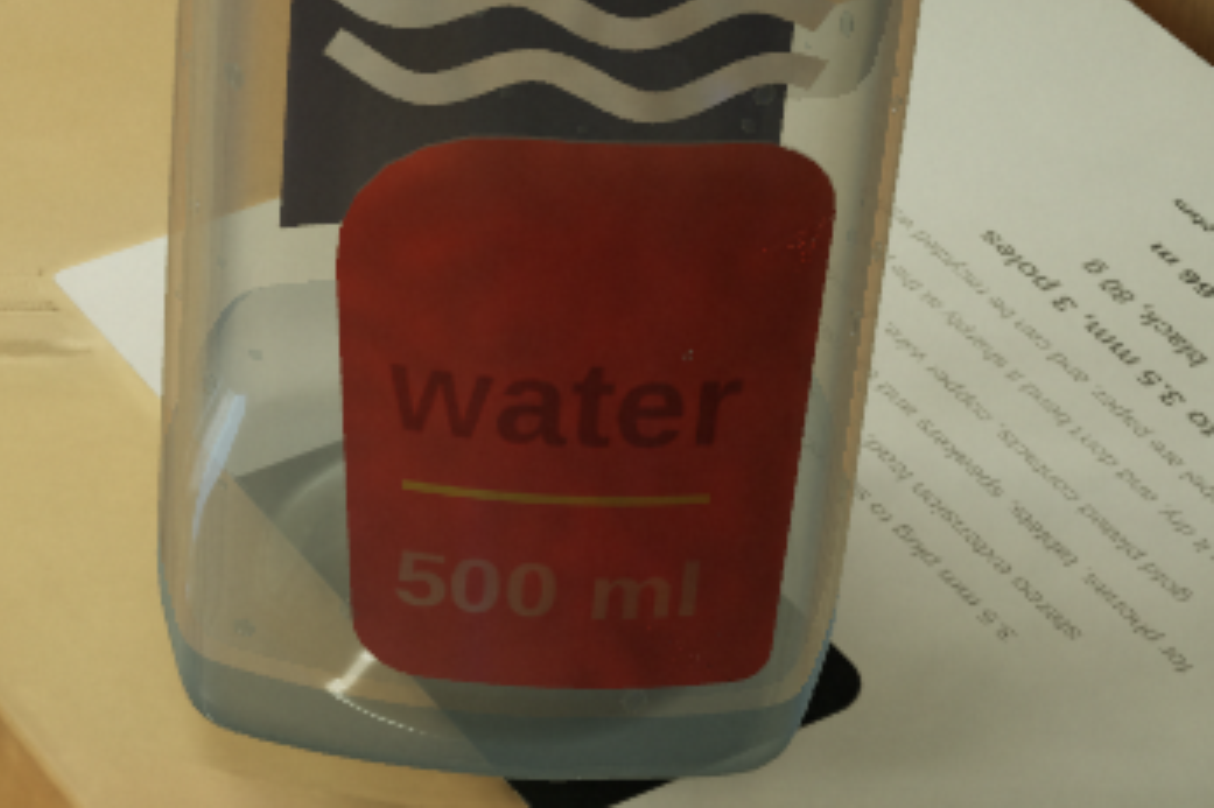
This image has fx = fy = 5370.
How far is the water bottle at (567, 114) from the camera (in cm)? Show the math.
Physical size ~ 6.0 cm
Edge pixels: (172, 99), (905, 128)
Size in pixels = sqrt((905 - 172)**2 + (128 - 99)**2) = 734 px
Distance from the camera = focal length * physical size / size in pixels = 5370 * 6.0 / 734 = 43.9 cm
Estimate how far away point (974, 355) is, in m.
0.530
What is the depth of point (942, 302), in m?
0.537
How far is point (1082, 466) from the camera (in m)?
0.517
